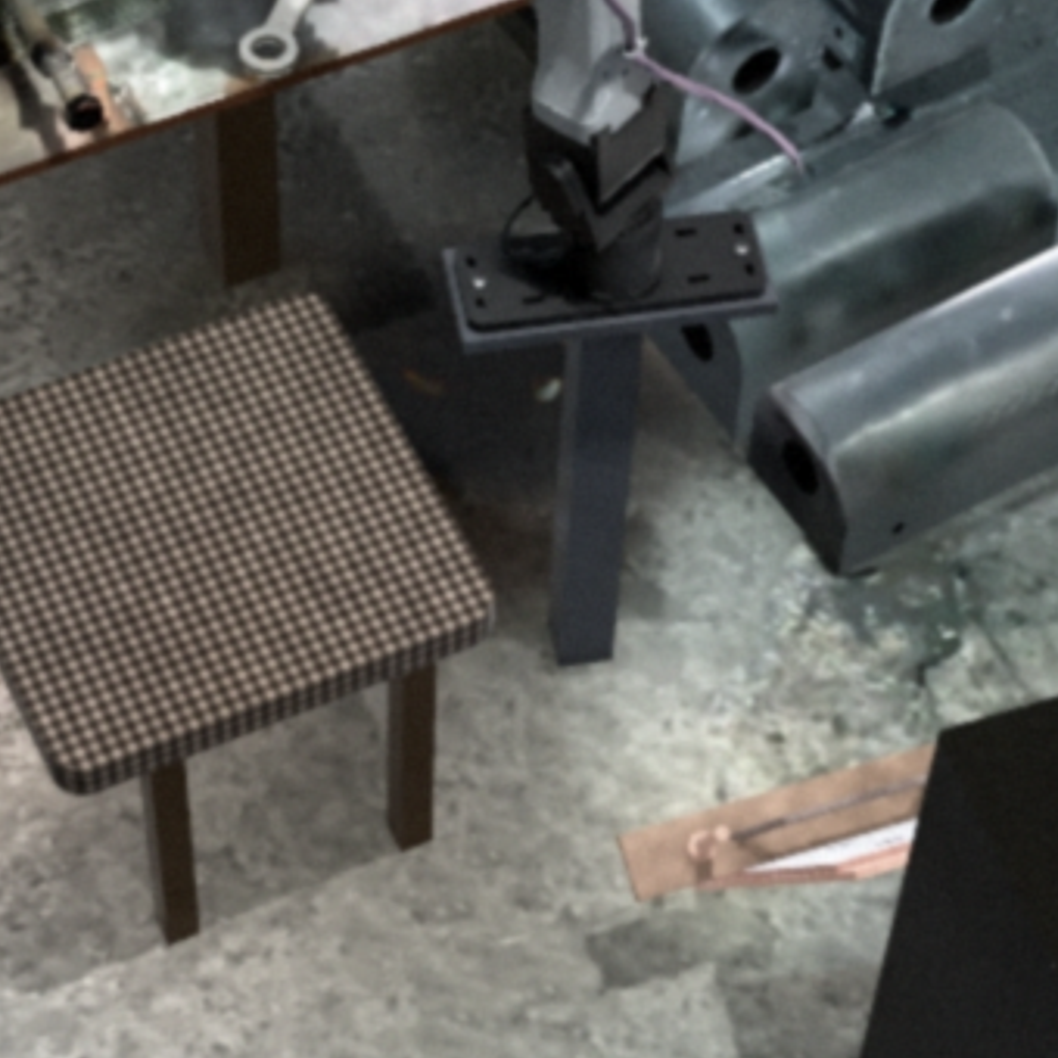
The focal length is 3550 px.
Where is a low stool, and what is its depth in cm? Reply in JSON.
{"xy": [247, 530], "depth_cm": 236.1}
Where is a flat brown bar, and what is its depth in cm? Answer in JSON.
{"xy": [838, 813], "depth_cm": 245.0}
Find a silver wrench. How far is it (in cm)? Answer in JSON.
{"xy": [287, 7], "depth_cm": 245.7}
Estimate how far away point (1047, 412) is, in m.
2.72
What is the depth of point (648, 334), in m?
2.86
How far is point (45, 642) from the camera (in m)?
2.31
